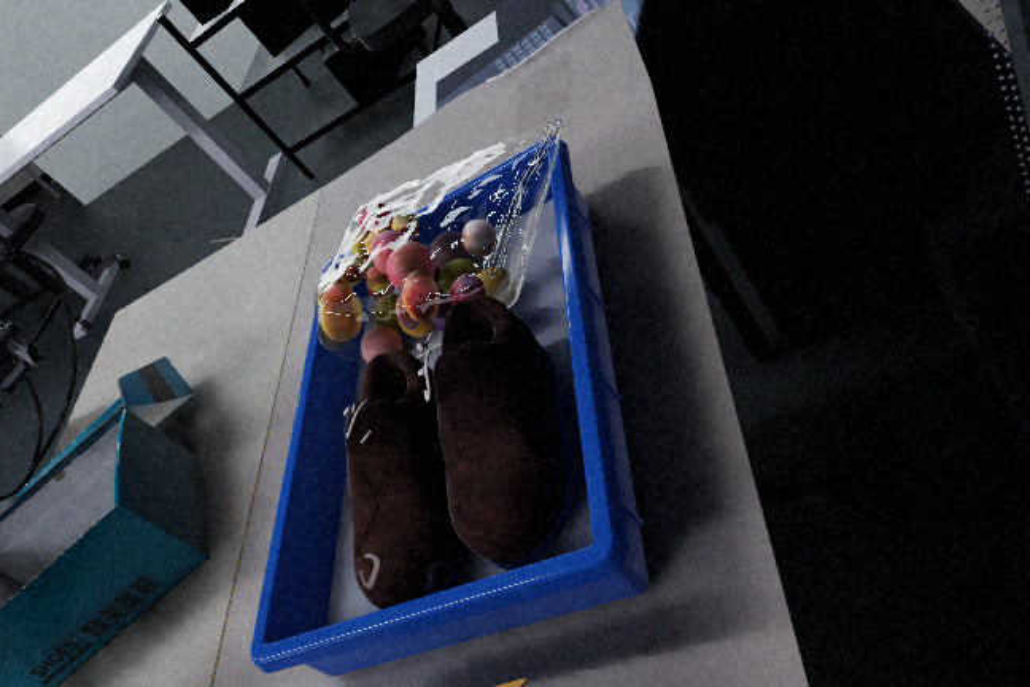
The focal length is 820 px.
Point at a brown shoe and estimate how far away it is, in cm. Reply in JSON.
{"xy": [514, 465], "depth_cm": 45.4}
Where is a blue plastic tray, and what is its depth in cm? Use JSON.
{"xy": [615, 519], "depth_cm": 39.9}
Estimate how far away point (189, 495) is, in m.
0.73
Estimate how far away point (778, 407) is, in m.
1.34
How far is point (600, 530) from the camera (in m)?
0.40
